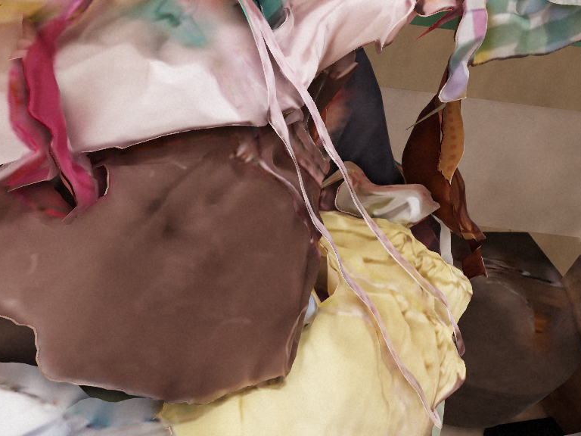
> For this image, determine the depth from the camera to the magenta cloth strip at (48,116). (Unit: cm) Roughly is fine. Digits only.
26
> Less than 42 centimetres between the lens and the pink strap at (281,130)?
Yep
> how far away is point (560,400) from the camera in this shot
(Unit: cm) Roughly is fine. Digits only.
102
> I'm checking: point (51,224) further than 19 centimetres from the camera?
Yep
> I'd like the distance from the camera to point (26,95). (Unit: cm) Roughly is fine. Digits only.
26
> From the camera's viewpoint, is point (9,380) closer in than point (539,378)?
Yep
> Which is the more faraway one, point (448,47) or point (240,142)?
point (448,47)
